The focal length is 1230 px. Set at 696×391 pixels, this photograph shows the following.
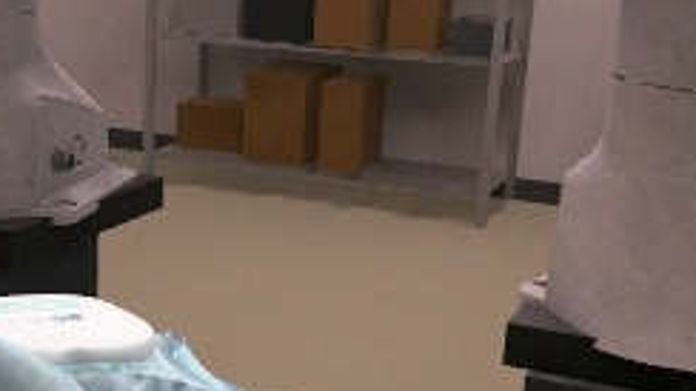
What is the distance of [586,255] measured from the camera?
0.679m

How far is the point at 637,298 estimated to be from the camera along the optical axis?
65.0 centimetres

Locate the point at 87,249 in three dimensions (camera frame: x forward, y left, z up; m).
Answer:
(0.909, 0.196, -0.040)

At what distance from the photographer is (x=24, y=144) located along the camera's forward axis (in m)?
0.822

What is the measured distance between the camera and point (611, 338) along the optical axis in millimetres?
656

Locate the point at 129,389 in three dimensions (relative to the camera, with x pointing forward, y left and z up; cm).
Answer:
(50.0, 9.0, -8.0)

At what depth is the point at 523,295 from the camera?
0.725 metres

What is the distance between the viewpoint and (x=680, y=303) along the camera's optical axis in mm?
640

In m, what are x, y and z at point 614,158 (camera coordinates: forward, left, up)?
(0.666, -0.141, 0.019)

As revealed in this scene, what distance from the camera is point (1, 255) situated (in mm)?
796

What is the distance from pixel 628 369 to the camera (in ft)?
2.162

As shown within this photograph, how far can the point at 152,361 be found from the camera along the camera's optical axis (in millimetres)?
526
